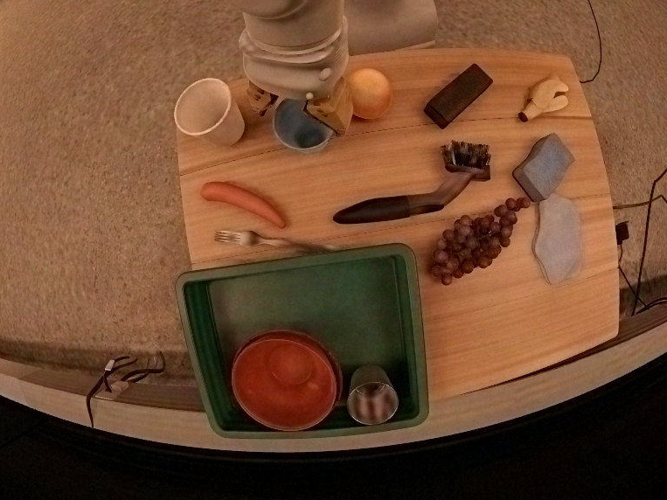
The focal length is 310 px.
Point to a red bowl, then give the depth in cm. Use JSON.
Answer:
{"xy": [288, 374], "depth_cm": 45.4}

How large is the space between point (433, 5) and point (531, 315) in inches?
30.47

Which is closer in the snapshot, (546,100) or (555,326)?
(546,100)

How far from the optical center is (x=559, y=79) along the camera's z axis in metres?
0.440

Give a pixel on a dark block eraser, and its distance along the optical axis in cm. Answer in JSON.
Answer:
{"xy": [470, 86], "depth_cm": 41.5}

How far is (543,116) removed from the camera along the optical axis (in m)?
0.445

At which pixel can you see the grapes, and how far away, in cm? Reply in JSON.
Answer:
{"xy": [462, 232], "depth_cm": 41.0}

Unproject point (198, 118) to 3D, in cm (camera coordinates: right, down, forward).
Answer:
(-20.9, -20.3, 42.2)

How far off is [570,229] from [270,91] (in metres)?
0.522

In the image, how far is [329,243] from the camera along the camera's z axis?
467mm

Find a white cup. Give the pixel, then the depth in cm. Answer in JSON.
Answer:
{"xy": [202, 113], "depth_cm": 42.6}

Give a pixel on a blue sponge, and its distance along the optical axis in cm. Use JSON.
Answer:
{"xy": [538, 175], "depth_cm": 41.0}

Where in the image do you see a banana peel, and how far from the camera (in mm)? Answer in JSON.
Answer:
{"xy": [545, 87], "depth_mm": 416}

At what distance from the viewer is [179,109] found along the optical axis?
0.373 meters

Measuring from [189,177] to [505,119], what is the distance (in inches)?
21.51

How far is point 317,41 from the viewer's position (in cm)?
19.9

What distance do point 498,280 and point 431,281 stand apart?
4.66 inches

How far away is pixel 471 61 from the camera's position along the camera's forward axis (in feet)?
1.467

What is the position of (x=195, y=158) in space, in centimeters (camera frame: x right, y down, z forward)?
(-23.0, -15.2, 47.1)

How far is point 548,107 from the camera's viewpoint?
1.407 ft

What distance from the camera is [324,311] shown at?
0.466m
